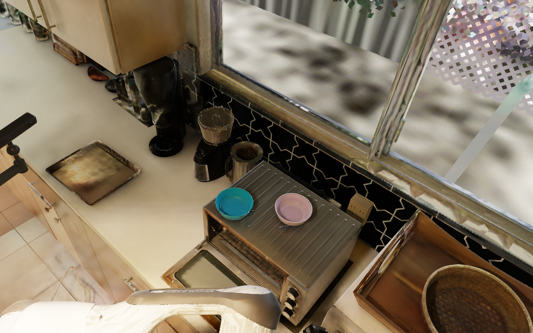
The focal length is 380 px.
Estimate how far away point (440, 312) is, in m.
0.954
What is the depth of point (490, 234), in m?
1.122
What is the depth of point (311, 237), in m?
1.160
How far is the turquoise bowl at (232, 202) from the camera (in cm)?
117.1
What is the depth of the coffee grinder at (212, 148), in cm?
159.6
